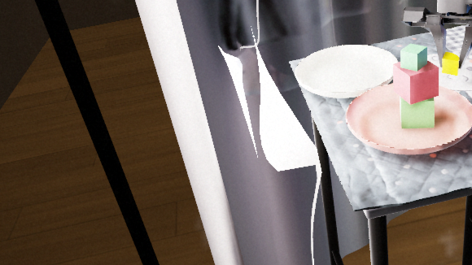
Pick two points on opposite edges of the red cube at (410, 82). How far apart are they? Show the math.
True size ≈ 6.8 cm
Edge pixels: (393, 83), (438, 81)
Apparent size = sqrt((438 - 393)^2 + (83 - 81)^2) = 45 px
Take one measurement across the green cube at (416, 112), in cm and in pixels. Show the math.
True size ≈ 5.1 cm
Edge pixels: (400, 112), (434, 112)
Apparent size = 434 - 400 = 34 px
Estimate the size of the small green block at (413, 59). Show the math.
True size ≈ 4.2 cm
Edge pixels: (413, 43), (413, 70)
Apparent size = 70 - 43 = 27 px
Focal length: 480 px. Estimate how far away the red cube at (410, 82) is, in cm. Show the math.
Depth = focal length * true size / apparent size = 480 * 6.8 / 45 = 72.5 cm
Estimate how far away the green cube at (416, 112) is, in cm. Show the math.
Depth = focal length * true size / apparent size = 480 * 5.1 / 34 = 72.0 cm
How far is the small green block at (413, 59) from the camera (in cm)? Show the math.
Depth = focal length * true size / apparent size = 480 * 4.2 / 27 = 74.7 cm
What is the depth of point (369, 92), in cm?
84.0
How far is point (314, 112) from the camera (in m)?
0.859
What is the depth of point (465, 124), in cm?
73.9
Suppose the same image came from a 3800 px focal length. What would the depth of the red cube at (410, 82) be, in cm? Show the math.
Depth = focal length * true size / apparent size = 3800 * 6.8 / 45 = 574.2 cm
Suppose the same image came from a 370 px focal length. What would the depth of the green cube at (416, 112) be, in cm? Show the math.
Depth = focal length * true size / apparent size = 370 * 5.1 / 34 = 55.5 cm
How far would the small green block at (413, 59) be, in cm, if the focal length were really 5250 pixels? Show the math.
Depth = focal length * true size / apparent size = 5250 * 4.2 / 27 = 816.7 cm
